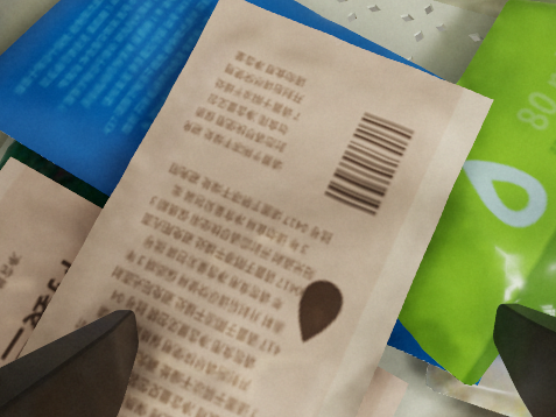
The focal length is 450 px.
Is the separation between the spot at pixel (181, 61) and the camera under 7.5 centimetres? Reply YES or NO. NO
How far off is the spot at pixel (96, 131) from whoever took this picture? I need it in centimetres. 14.3
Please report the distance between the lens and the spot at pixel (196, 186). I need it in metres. 0.121
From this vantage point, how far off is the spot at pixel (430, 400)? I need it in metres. 0.132
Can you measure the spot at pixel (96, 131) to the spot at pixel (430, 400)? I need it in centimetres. 13.2
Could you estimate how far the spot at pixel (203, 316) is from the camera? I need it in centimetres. 11.1
